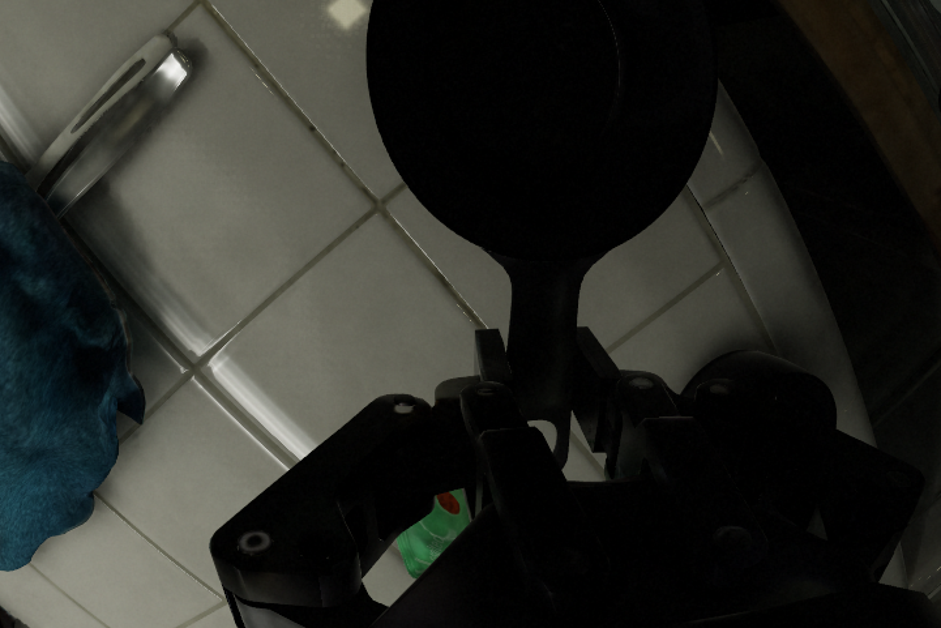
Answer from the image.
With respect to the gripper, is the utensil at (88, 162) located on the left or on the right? Left.
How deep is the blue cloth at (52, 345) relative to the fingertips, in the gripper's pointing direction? 1.5 inches.
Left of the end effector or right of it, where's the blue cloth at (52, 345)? Left.
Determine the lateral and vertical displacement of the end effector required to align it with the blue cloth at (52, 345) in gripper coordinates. Left 7.6 inches and down 0.4 inches.
